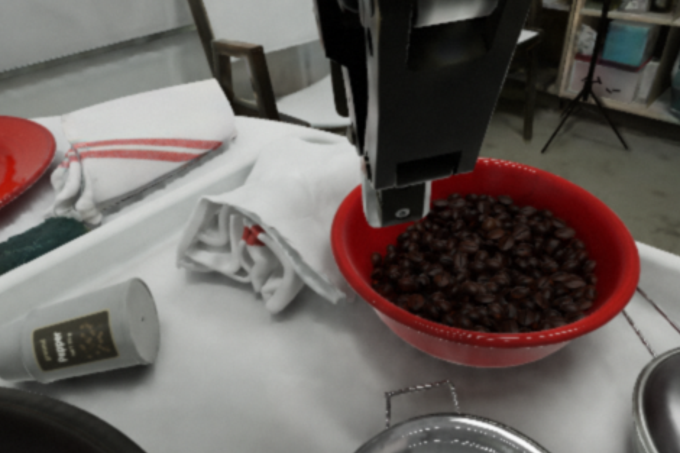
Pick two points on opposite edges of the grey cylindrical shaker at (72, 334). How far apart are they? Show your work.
Physical span ≈ 3.9 cm
Edges: (62, 301), (85, 374)
Span in pixels = √((85 - 62)² + (374 - 301)²) = 77 px
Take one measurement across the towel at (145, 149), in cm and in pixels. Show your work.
Physical span ≈ 15.8 cm
Edges: (50, 177), (234, 124)
Span in pixels = √((234 - 50)² + (177 - 124)²) = 191 px
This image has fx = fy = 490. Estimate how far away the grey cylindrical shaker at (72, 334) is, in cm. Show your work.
Depth = focal length · physical span / span in pixels = 490 · 3.9 / 77 = 24.8 cm
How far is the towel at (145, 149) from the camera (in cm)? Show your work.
Depth = focal length · physical span / span in pixels = 490 · 15.8 / 191 = 40.5 cm
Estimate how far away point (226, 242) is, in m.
0.299
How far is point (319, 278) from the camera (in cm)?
27.4
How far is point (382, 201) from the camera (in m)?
0.144
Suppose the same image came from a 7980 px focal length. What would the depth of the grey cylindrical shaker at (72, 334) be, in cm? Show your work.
Depth = focal length · physical span / span in pixels = 7980 · 3.9 / 77 = 404.2 cm
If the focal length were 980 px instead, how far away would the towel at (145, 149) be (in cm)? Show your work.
Depth = focal length · physical span / span in pixels = 980 · 15.8 / 191 = 81.1 cm
